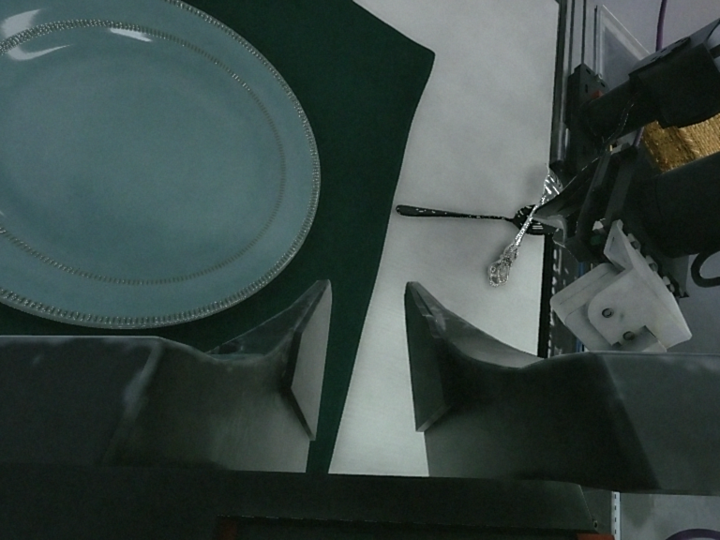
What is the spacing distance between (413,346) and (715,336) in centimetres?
71.4

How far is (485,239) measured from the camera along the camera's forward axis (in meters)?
0.366

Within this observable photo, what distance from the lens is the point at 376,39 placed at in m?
0.328

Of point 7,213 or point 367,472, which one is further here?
point 367,472

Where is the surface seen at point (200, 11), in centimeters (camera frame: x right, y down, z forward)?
(-11.1, -18.0, 24.2)

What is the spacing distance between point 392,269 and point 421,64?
0.683ft

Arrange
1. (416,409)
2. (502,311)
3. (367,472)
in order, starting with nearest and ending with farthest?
(416,409)
(367,472)
(502,311)

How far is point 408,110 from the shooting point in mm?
336

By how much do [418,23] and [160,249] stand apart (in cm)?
36.5

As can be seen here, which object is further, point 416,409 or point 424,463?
point 424,463

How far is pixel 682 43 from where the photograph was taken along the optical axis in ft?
1.188

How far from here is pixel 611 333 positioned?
195 mm

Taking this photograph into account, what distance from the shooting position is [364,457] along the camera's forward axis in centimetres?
26.0

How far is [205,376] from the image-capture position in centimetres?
4.4

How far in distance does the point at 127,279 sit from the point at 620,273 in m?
0.270

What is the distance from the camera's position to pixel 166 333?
0.213 meters

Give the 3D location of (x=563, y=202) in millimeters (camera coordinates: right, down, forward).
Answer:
(181, -60, 309)
